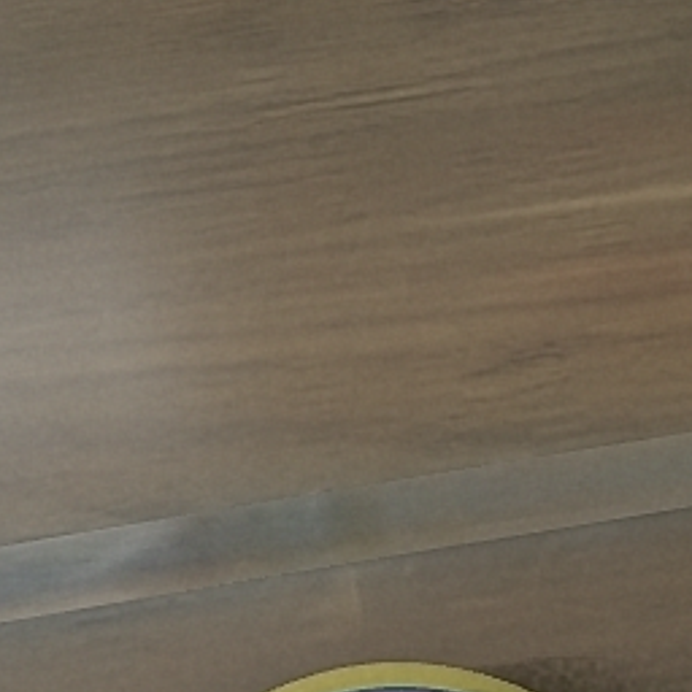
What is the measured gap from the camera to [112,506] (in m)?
0.241

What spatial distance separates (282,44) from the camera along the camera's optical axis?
0.336 metres

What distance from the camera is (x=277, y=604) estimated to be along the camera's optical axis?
224 millimetres

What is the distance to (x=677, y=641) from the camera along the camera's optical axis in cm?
21.5

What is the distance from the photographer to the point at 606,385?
254 mm

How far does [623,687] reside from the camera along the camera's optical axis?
210 millimetres

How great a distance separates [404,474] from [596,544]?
0.142ft

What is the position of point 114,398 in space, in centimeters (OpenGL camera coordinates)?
(-5.4, -1.3, -25.9)

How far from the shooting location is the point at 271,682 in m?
0.214

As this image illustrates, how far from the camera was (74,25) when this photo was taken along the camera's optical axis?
0.347 metres

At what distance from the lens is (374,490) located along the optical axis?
0.240 meters

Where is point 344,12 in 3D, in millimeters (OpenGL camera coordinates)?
(-1, 98, -344)

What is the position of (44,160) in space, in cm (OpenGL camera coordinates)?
(-8.3, 5.0, -31.1)
